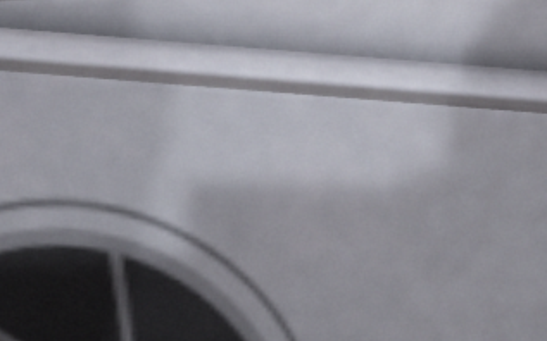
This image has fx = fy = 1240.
### Less than 5.2 centimeters from the camera: is that where the surface at x=50, y=162 is?
no

### What is the distance between the camera and the surface at x=49, y=231?
8.2 centimeters

### Please report the distance between the lens and the surface at x=90, y=42.
8.3 centimeters

### From where this photo was taken, how far away is the surface at x=521, y=24?
8.4 centimeters

### Does the surface at x=152, y=21 fall at a range of less than 15 centimeters from the camera?
yes

